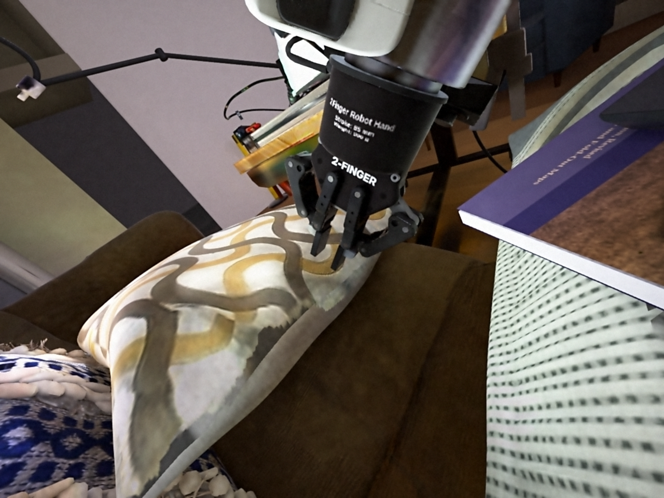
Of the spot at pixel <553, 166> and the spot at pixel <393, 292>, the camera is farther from the spot at pixel <393, 292>.
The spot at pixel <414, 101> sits 12.5 centimeters from the camera.
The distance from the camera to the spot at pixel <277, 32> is 43.4 centimeters.
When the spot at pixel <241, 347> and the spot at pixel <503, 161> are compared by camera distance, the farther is the spot at pixel <503, 161>.
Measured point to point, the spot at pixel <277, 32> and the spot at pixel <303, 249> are 43.6 centimeters apart.
